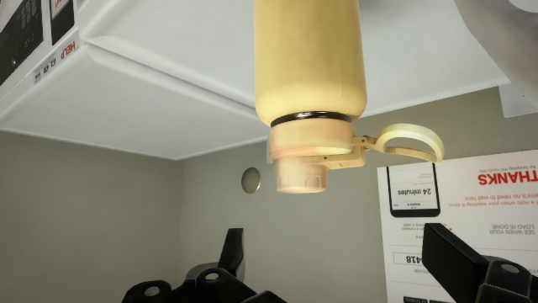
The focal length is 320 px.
Sideways, where's pixel column 354, row 66 compared to the fingertips? (in mm) Use a full sentence.
Answer: The arm's lateral step to align the jaws with pixel column 354, row 66 is 33 millimeters right.
Looking at this frame, should the TCP go left to align with pixel column 283, row 91? Answer yes or no.
Answer: Yes
does pixel column 432, row 157 fall within 200 millimeters of gripper tips
Answer yes or no.
Answer: Yes
gripper pushed 36 millimeters where it points... still short of pixel column 283, row 91? Answer yes or no.
Answer: Yes
